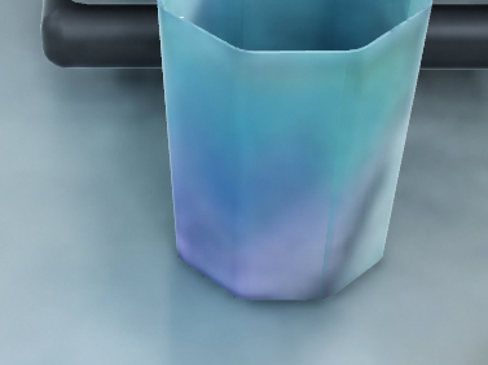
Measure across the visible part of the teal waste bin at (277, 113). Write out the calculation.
Real span: about 20.3 cm
Edge pixels: (166, 115), (410, 115)
Span in the image = 410 - 166 = 244 px
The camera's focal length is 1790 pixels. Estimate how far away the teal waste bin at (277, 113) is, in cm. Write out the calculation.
Distance = focal length * real span / span in the image = 1790 * 20.3 / 244 = 148.9 cm
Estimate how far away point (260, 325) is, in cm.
156.4
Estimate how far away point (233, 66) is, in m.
1.410
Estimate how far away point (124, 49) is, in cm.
174.1
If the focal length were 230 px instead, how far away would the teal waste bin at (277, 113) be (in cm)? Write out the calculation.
Distance = focal length * real span / span in the image = 230 * 20.3 / 244 = 19.1 cm
